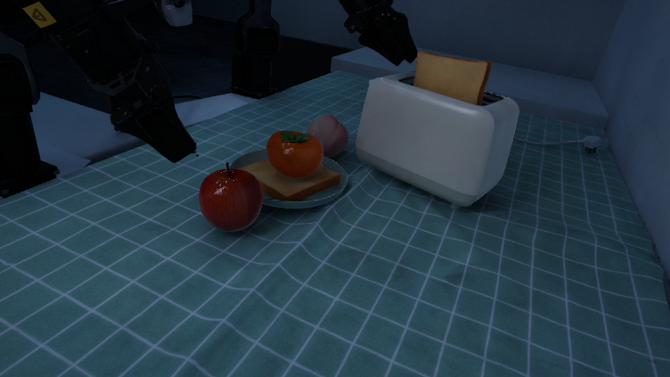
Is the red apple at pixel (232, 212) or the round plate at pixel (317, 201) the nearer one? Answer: the red apple
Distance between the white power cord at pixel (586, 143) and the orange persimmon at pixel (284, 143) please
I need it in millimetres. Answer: 728 millimetres
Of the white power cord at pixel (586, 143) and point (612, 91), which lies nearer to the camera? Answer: the white power cord at pixel (586, 143)
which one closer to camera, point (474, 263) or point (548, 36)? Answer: point (474, 263)
